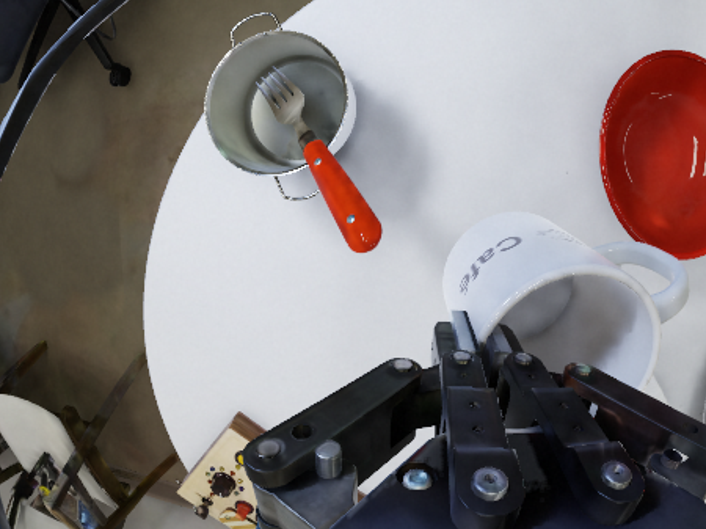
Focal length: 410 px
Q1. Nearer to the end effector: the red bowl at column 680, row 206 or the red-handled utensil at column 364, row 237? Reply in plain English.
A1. My pick is the red-handled utensil.

